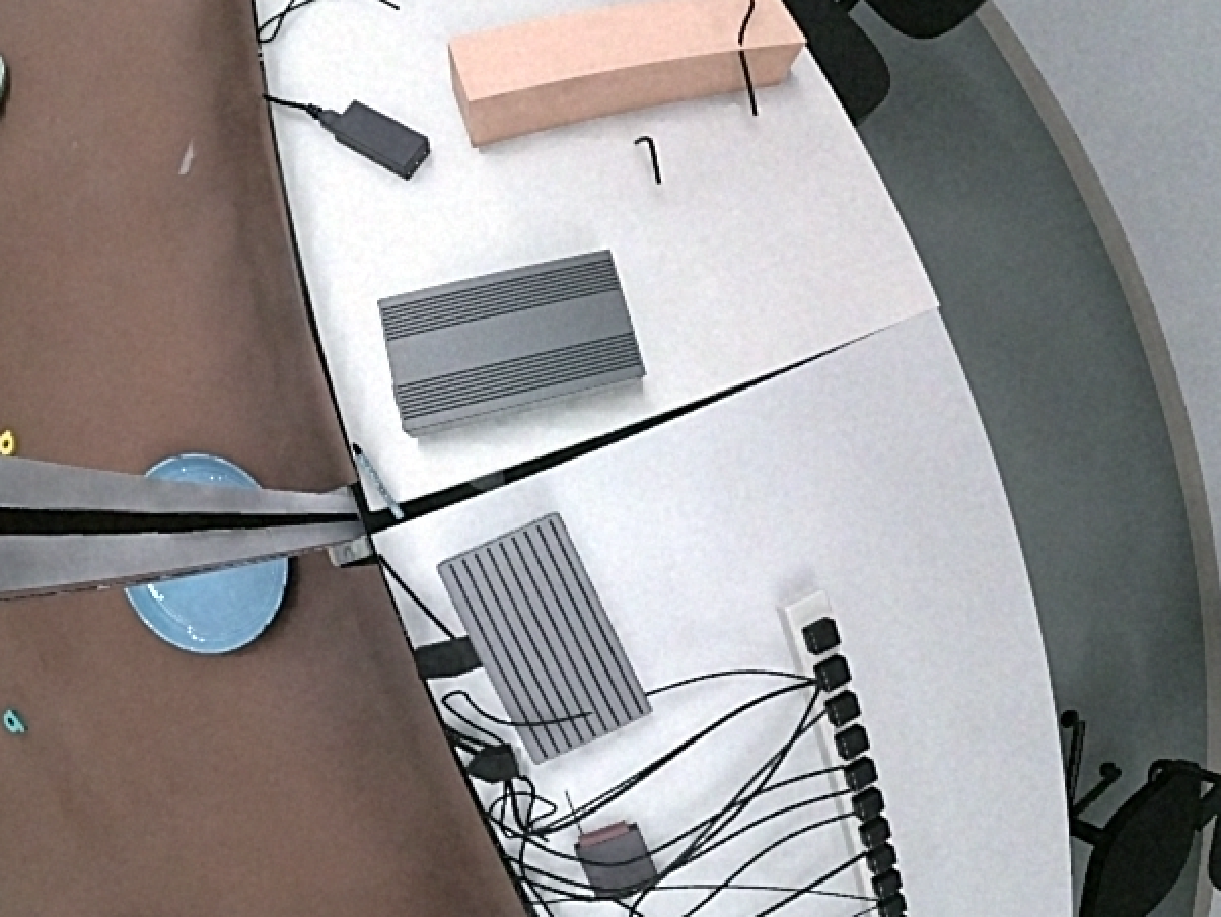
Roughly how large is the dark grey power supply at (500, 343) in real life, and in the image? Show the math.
Real span ≈ 22.5 cm
Edges: (389, 370), (628, 314)
Span in the image = √((628 - 389)² + (370 - 314)²) = 245 px
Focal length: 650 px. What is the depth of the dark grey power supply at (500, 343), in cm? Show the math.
Distance = focal length · real span / span in the image = 650 · 22.5 / 245 = 59.7 cm
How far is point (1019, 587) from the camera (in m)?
0.63
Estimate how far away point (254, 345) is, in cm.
62.3
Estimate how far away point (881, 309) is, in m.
0.69
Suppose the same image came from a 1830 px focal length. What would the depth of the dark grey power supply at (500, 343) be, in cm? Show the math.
Distance = focal length · real span / span in the image = 1830 · 22.5 / 245 = 168.1 cm
